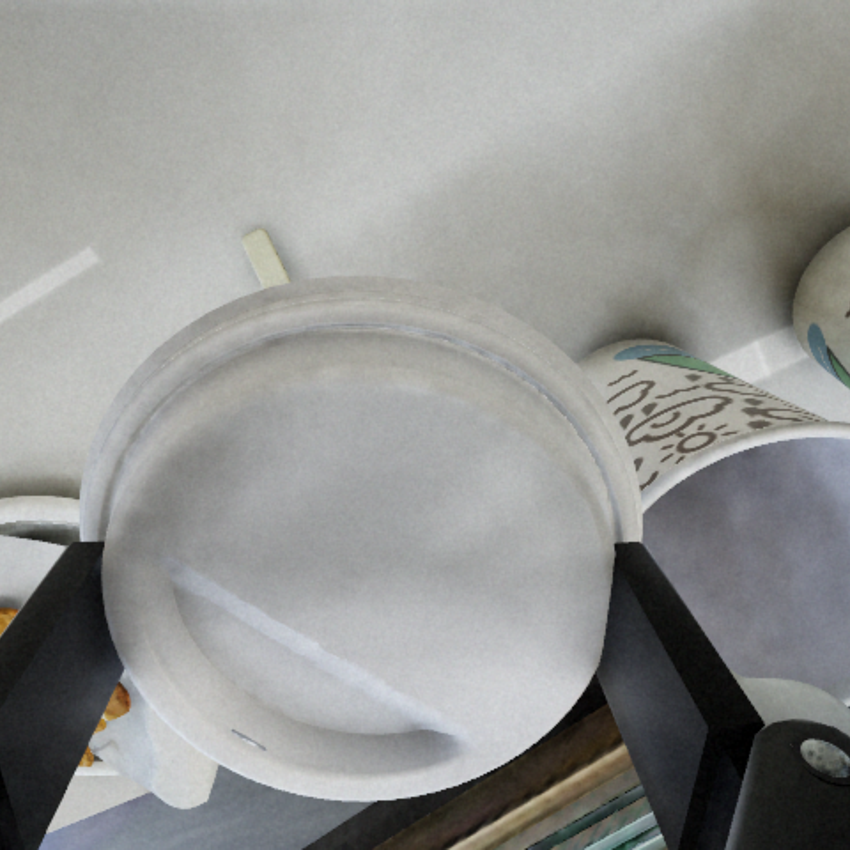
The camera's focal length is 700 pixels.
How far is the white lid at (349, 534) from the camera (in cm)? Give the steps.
Physical size ~ 8.1 cm
Edges: (90, 446), (607, 621)
Size in pixels = sqrt((607 - 90)**2 + (621 - 446)**2) = 546 px
Depth = focal length * physical size / size in pixels = 700 * 8.1 / 546 = 10.4 cm
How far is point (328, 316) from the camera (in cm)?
9.6
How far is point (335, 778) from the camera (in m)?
0.116
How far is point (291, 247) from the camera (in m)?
0.248
